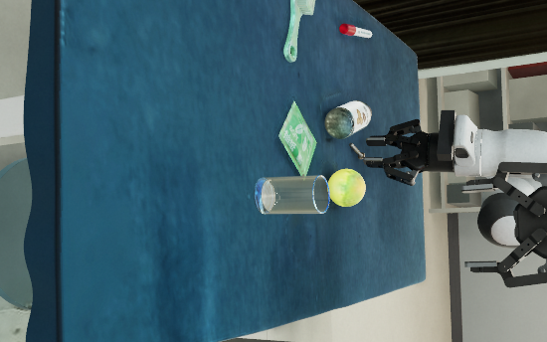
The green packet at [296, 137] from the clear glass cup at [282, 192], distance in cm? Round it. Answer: About 17 cm.
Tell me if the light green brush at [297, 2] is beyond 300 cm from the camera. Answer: Nope.
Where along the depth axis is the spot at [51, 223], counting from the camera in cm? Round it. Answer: About 61 cm.
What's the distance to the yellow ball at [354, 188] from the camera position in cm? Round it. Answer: About 109 cm.
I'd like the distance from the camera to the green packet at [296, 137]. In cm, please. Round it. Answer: About 103 cm.
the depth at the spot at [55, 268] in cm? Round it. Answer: About 61 cm.
